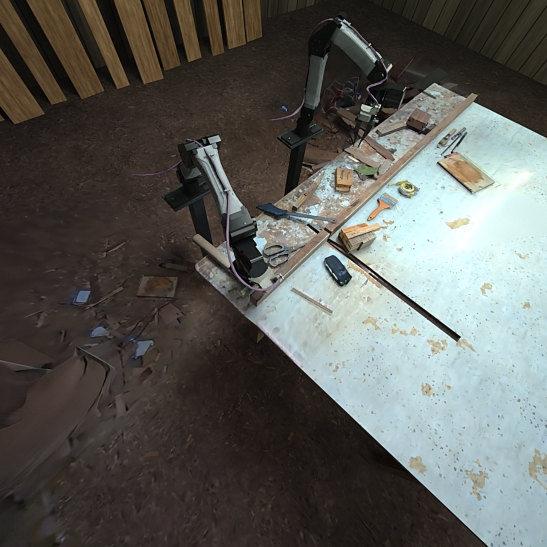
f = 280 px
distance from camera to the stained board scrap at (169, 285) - 5.6 ft
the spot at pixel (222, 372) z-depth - 5.0 ft
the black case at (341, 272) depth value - 3.2 ft
